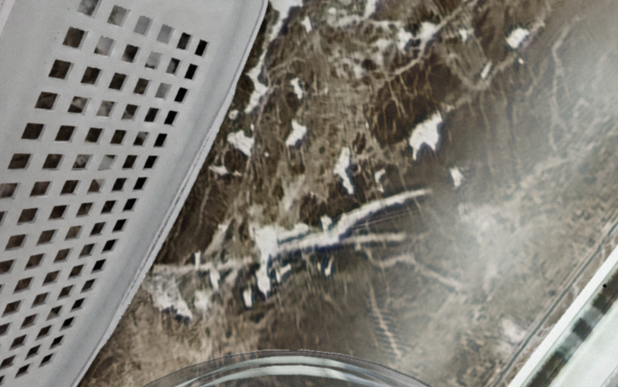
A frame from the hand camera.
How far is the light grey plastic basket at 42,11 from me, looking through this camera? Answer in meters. About 0.158 m
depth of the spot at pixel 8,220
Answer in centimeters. About 19.2 cm
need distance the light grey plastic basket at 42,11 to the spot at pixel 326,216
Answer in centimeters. About 14.7 cm
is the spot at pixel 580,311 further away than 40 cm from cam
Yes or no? No
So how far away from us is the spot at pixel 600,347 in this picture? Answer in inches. About 10.7 in
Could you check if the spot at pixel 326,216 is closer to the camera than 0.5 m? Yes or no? Yes
